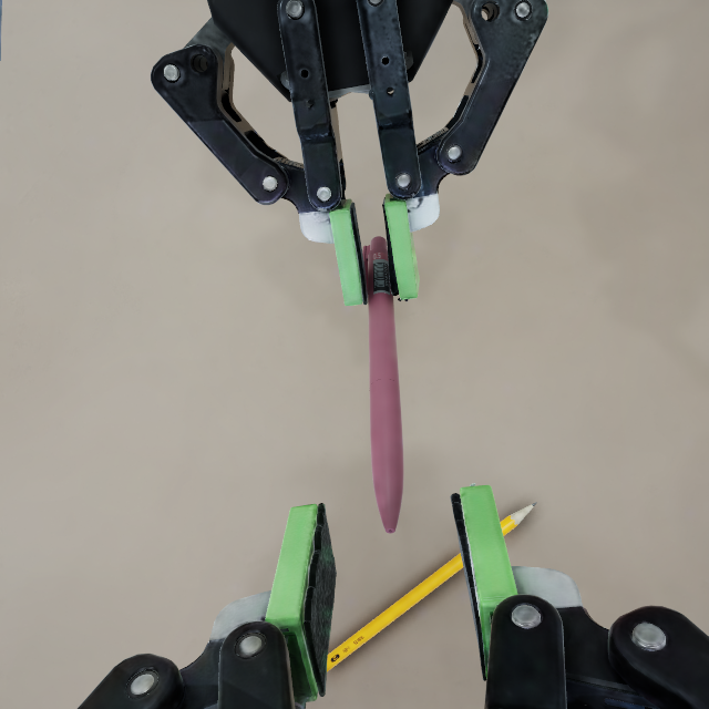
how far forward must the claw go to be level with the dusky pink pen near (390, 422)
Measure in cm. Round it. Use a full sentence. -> To be level with the dusky pink pen near (390, 422), the gripper must still advance 4 centimetres.
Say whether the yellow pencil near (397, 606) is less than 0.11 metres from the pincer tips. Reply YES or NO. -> NO.
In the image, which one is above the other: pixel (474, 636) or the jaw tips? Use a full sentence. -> The jaw tips appear above pixel (474, 636) in the image.
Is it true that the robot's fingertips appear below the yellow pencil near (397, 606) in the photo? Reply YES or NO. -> NO.
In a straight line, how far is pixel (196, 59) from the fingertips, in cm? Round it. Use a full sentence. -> The distance from the fingertips to pixel (196, 59) is 16 centimetres.
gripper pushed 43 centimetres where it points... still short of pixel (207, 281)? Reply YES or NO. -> NO.
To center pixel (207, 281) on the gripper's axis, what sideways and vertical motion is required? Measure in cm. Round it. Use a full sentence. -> The sideways and vertical offset from the gripper's axis to pixel (207, 281) is 12 centimetres to the left and 2 centimetres down.
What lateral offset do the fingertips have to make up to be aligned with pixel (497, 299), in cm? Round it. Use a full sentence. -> The left-right offset of pixel (497, 299) with respect to the end effector is 7 centimetres to the right.
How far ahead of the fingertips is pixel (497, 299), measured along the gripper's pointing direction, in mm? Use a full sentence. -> Pixel (497, 299) lies ahead of the gripper tips, along the gripper axis, by 264 millimetres.
